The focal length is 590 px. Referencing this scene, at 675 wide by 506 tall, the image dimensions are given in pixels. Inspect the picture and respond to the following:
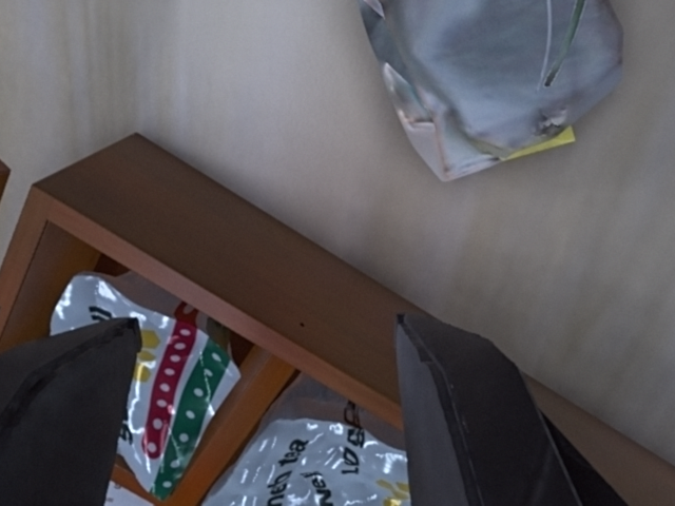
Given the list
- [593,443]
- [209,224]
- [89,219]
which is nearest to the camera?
[89,219]

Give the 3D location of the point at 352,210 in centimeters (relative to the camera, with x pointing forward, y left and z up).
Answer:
(16.7, -0.4, 1.2)

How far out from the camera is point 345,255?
0.173 m

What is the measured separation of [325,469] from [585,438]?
0.244ft

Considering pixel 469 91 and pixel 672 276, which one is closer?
pixel 469 91

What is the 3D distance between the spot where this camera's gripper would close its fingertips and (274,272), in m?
0.058

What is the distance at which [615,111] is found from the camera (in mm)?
147

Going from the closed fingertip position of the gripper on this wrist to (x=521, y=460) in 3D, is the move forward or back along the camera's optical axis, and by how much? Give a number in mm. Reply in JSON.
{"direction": "back", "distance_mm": 42}

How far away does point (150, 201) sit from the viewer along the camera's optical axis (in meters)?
0.141

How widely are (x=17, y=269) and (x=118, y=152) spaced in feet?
0.127

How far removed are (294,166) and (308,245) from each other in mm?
22

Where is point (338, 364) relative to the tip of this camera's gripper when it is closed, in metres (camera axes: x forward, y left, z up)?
(0.042, -0.011, -0.013)

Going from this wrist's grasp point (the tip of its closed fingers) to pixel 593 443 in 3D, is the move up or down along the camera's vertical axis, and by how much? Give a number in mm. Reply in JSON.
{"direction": "down", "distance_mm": 42}

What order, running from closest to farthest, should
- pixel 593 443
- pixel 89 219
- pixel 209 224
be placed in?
pixel 89 219
pixel 209 224
pixel 593 443

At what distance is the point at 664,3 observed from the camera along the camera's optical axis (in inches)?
5.38

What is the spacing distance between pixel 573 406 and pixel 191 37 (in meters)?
0.151

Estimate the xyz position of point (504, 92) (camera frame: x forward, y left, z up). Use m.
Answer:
(0.122, -0.034, 0.033)

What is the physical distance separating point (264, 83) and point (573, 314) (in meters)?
0.107

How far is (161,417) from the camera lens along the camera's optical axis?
5.85 inches

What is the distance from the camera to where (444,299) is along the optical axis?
0.175m

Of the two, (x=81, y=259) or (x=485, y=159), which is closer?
(x=485, y=159)

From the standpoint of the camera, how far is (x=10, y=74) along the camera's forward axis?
16.5 cm

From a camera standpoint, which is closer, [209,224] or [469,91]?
[469,91]

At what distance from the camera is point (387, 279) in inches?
6.88

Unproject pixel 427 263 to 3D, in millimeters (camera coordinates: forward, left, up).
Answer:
(171, -26, -3)

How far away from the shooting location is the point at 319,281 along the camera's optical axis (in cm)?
15.5

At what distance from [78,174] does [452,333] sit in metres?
0.099
